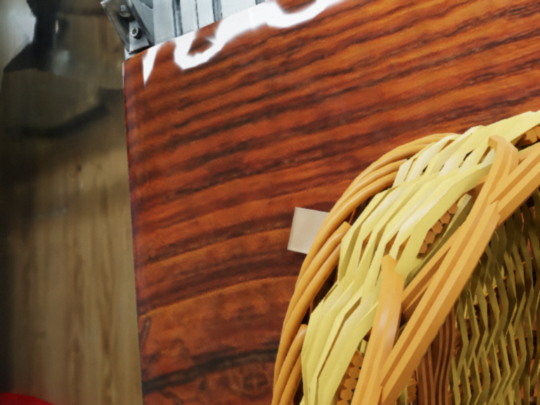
Is pixel column 499, row 133 further back in the scene than pixel column 310, row 242? Yes or no? Answer: no
Depth reading at pixel column 446, row 351? No need to be exact. Answer: 17 cm
How far off is pixel column 300, row 113 from whoever took this picture? No need to be exact. Answer: 47 cm
does the camera sit more than 30 cm from pixel column 362, row 107
Yes or no? Answer: yes
Estimate the camera's range to pixel column 413, row 299. No need to be exact. Answer: 10 cm
the depth at pixel column 233, row 175? No need to be exact. Answer: 49 cm
In three-dimensional space, how far apart are pixel column 413, row 299 and pixel column 310, row 242? No need to be exact. Answer: 32 cm
